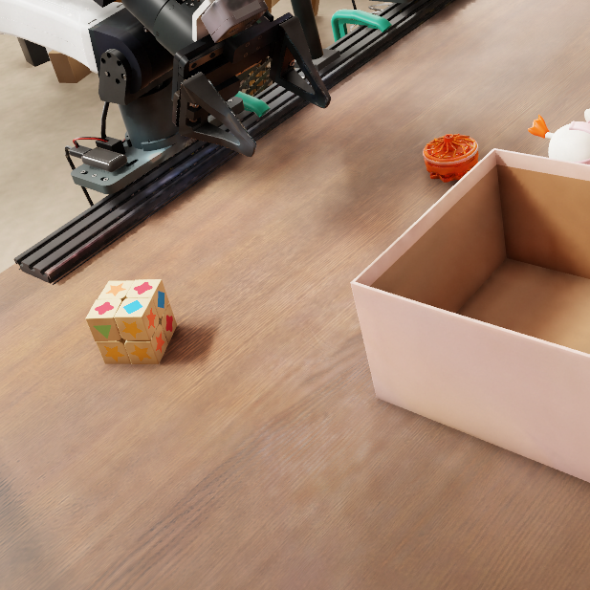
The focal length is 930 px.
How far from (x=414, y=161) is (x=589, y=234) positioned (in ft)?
0.88

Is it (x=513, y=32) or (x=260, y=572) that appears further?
(x=513, y=32)

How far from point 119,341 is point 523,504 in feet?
1.12

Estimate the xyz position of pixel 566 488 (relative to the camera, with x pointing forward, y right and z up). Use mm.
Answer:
(571, 164, -117)

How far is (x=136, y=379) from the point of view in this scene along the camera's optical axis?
742 millimetres

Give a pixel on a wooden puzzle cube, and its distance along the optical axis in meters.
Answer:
(130,316), 0.725 meters

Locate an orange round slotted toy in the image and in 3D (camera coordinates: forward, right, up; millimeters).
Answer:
(454,163), at (863, 148, 122)

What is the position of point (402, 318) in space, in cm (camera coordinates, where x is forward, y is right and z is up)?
(59.3, 6.8, -1.5)

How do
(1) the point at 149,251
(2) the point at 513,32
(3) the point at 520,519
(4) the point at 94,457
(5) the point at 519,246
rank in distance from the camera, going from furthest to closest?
(2) the point at 513,32
(1) the point at 149,251
(5) the point at 519,246
(4) the point at 94,457
(3) the point at 520,519

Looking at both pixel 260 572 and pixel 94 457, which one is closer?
pixel 260 572

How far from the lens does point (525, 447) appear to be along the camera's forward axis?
0.59m

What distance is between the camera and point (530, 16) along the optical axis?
3.781 ft

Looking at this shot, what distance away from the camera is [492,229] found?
733 millimetres

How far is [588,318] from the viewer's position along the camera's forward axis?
0.68 m

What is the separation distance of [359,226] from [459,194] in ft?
0.60

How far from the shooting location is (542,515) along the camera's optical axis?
0.56 metres

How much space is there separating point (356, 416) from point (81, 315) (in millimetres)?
299

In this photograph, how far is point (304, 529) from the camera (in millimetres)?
587

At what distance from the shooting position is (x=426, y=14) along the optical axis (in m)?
1.22
